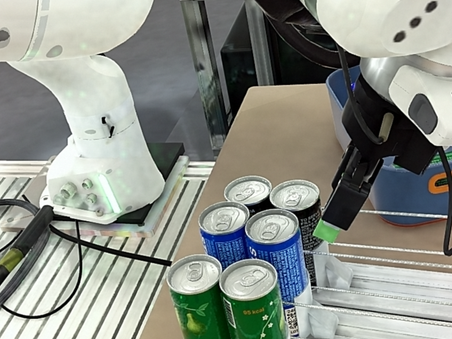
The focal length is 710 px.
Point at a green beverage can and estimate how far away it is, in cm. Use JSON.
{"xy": [262, 333], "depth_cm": 63.4}
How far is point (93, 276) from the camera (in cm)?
111.6
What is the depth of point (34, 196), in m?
1.313
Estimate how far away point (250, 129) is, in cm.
111.5
